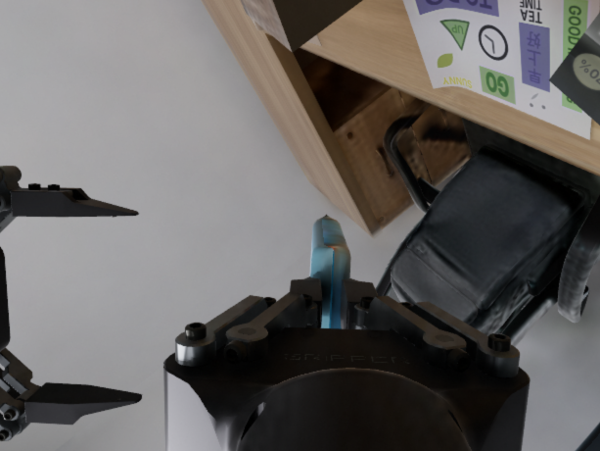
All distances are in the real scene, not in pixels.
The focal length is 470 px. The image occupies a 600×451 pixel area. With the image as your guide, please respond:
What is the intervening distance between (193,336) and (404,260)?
113.2cm

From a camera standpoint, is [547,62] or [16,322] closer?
[547,62]

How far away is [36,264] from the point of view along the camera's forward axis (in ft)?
5.086

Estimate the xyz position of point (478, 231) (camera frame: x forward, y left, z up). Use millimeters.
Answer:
(1103, -420, -15)

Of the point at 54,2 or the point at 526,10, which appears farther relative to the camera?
the point at 54,2

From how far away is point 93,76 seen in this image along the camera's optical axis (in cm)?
136.1

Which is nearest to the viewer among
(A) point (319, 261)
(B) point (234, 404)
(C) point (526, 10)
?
(B) point (234, 404)

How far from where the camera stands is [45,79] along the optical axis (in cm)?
131.2

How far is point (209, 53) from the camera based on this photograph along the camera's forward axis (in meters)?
1.475

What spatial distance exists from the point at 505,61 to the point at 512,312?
31.26 inches

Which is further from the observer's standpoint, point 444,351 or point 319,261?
point 319,261

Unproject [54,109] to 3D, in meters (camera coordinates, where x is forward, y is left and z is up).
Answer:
(1.356, 0.702, 0.332)

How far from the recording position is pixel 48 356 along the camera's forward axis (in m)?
1.734

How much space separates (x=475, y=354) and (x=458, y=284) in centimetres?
102.1

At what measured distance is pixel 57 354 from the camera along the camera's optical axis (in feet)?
5.730

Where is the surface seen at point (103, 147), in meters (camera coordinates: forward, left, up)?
(1.467, 0.609, 0.241)

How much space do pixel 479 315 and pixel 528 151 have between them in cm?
39.5

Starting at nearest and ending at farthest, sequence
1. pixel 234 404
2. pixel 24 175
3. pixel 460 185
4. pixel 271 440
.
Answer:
pixel 271 440 → pixel 234 404 → pixel 460 185 → pixel 24 175

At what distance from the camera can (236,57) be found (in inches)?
58.29

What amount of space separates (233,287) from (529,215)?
4.116 ft

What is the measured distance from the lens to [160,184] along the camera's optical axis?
1.609 metres

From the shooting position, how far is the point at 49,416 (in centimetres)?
25.8

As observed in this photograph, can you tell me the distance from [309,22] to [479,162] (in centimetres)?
84.4
